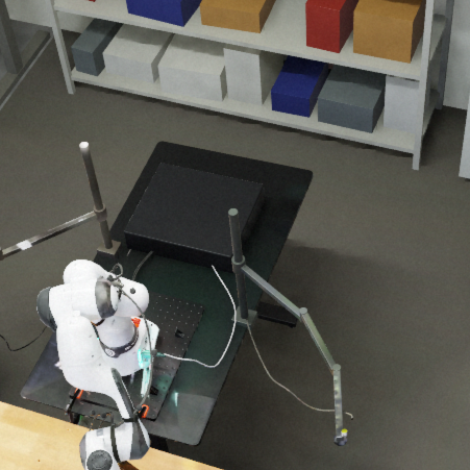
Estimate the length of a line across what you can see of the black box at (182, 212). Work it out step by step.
Real span ~ 41.4 cm
Edge pixels: (138, 202), (252, 229)
Span in pixels = sqrt((252 - 138)**2 + (229 - 202)**2) = 117 px
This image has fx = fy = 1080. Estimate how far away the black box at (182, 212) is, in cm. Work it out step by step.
Distance from the camera = focal length * real span / span in pixels = 1080 * 41.4 / 117 = 382.2 cm
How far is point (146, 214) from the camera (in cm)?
377.4
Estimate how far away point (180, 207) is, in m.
3.777
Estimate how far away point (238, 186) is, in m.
3.817
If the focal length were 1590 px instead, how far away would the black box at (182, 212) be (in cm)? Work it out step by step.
Distance from the camera = focal length * real span / span in pixels = 1590 * 41.4 / 117 = 562.6 cm
